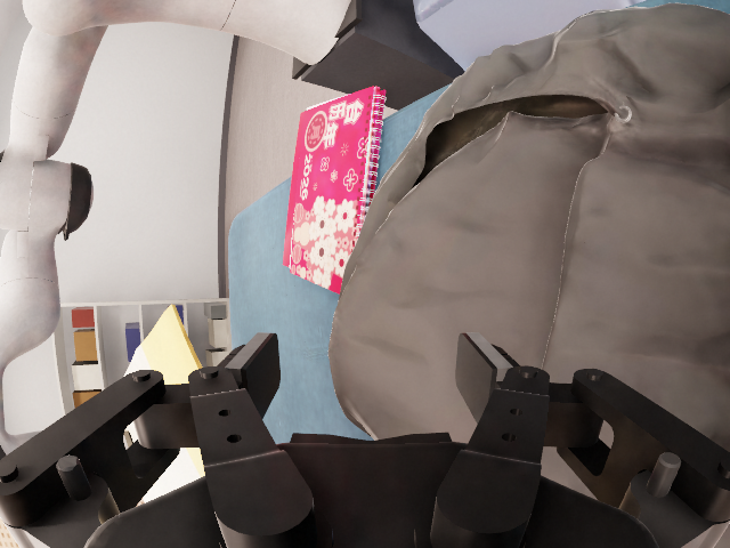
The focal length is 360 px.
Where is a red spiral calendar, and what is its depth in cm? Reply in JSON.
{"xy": [334, 145], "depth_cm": 36.4}
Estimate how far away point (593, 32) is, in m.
0.12
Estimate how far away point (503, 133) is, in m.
0.18
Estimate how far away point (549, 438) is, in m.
0.08
